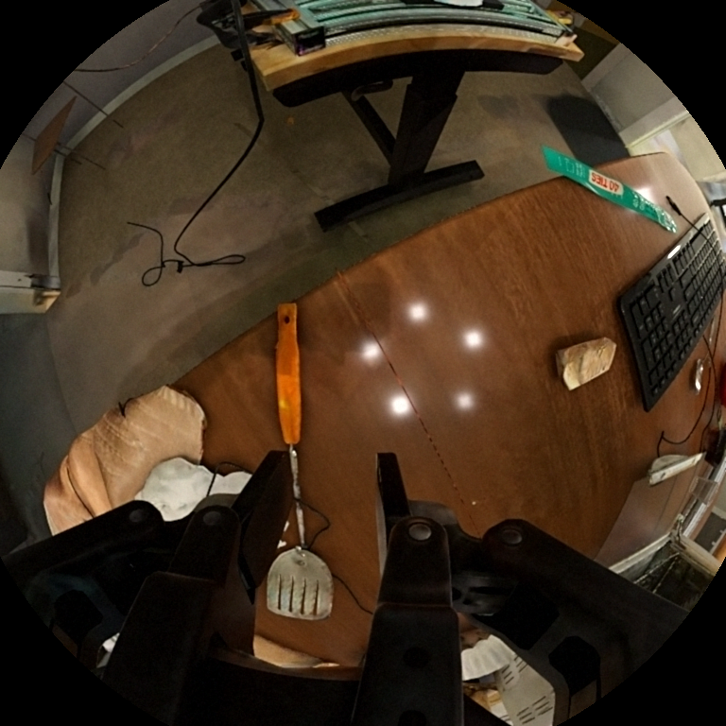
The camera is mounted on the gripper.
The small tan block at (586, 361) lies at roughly 19 cm from the camera.
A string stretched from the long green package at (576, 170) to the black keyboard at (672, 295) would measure 20 cm.
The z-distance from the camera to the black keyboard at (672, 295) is 19 cm.
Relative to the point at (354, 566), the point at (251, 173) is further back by 66 cm.
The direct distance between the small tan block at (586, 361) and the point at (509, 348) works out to 7 cm.
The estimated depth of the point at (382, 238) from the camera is 94 cm.
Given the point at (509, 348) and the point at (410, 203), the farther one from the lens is the point at (410, 203).
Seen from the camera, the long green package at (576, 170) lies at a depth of 19 cm.
